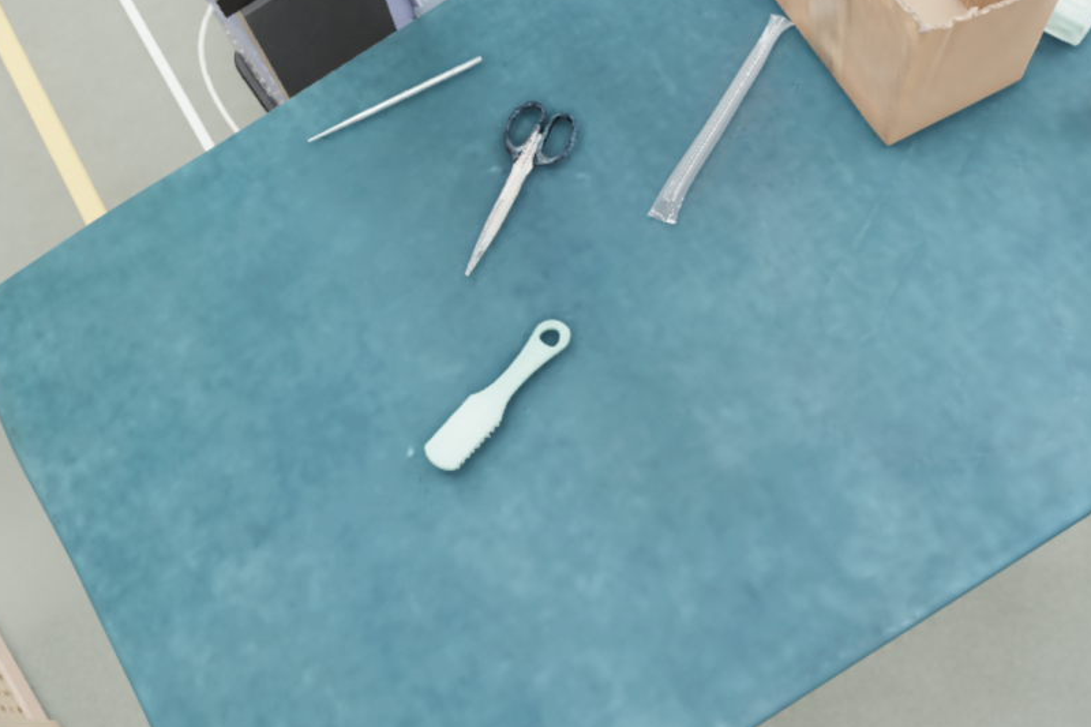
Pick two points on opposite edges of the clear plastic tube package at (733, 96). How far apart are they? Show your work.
Real span ≈ 21.6 cm
Edges: (659, 220), (781, 16)
Apparent span = sqrt((781 - 659)^2 + (220 - 16)^2) = 238 px
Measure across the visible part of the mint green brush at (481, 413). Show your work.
Real span ≈ 16.5 cm
Edges: (435, 465), (564, 323)
Apparent span = sqrt((564 - 435)^2 + (465 - 323)^2) = 192 px
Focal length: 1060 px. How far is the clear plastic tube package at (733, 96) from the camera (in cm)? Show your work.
Distance = focal length * real span / apparent span = 1060 * 21.6 / 238 = 96.2 cm
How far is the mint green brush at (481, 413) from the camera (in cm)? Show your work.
Distance = focal length * real span / apparent span = 1060 * 16.5 / 192 = 91.1 cm
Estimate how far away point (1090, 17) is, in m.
0.870
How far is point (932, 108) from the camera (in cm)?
86.4
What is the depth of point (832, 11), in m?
0.855
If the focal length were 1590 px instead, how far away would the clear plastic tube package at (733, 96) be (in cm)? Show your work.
Distance = focal length * real span / apparent span = 1590 * 21.6 / 238 = 144.3 cm
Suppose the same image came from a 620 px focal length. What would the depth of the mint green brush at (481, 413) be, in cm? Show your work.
Distance = focal length * real span / apparent span = 620 * 16.5 / 192 = 53.3 cm
